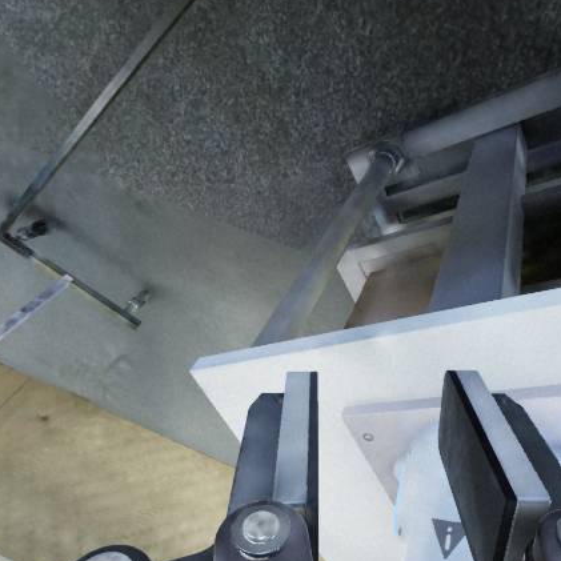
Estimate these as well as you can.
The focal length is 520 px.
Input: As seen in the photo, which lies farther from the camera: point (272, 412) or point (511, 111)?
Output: point (511, 111)
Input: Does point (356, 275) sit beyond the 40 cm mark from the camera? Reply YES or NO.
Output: YES
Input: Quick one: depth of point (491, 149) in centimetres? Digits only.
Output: 90.7
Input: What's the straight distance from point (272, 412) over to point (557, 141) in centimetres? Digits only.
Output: 103.4
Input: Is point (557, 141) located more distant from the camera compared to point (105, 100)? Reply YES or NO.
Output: NO
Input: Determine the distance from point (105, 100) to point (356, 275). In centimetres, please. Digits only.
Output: 69.1
